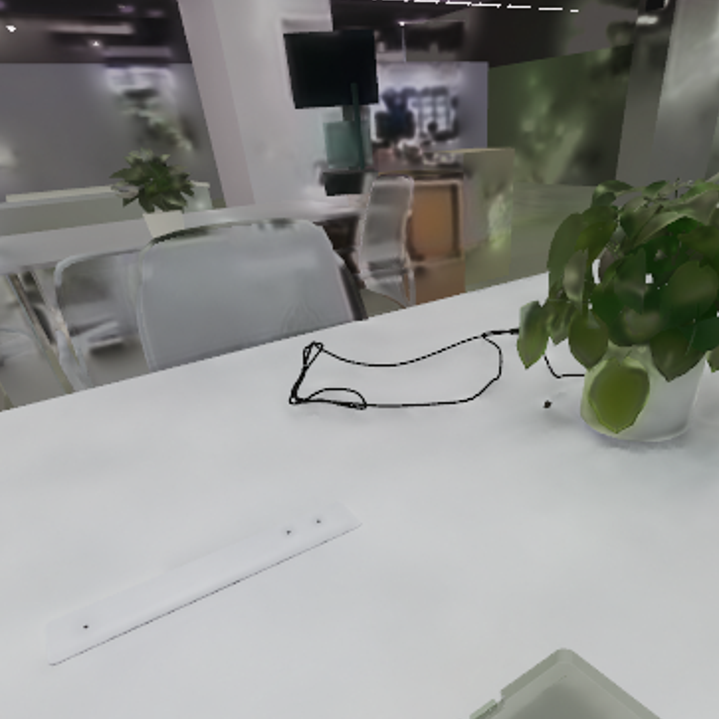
- Taking depth into account, what's the distance between point column 652, row 309 and the green plant at column 662, row 343?
- 43 mm
- Give the depth of the green plant at column 662, row 343 relative to the camera.
- 542 mm
- Could you estimate how far point column 290, row 331 is from the camera?
- 1180 mm
- nearer the camera? point column 401, row 407 or point column 230, row 280
- Point column 401, row 407
- Please tell me the depth of point column 652, row 309 as seen from the camera.
- 528 mm
- What's the as-the-crow-flies distance from point column 290, row 331 to point column 230, row 280?
- 150 mm
- Point column 272, row 224 is it farther from camera than point column 636, row 260? Answer yes or no.
- Yes
